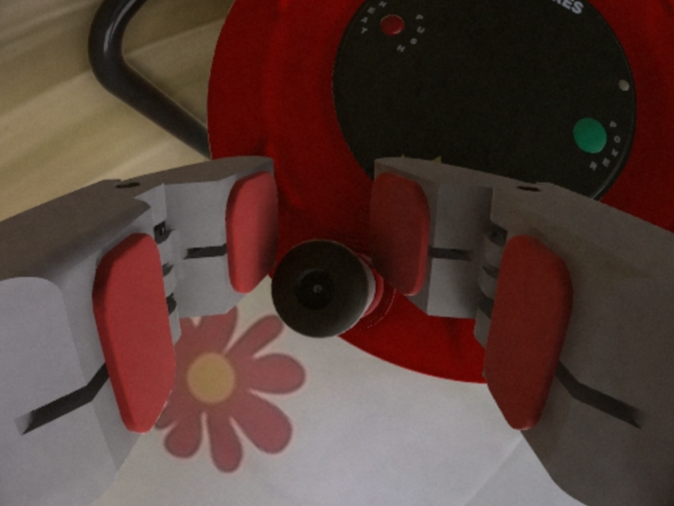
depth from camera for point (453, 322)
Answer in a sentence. Point (453, 322) sits 14.9 cm from the camera.
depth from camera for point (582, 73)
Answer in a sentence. Point (582, 73) sits 15.1 cm from the camera.
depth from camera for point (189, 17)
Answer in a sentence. Point (189, 17) sits 22.9 cm from the camera.
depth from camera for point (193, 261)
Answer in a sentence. Point (193, 261) sits 10.1 cm from the camera.
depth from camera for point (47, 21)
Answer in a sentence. Point (47, 21) sits 16.1 cm from the camera.
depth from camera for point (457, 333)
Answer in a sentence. Point (457, 333) sits 14.8 cm from the camera.
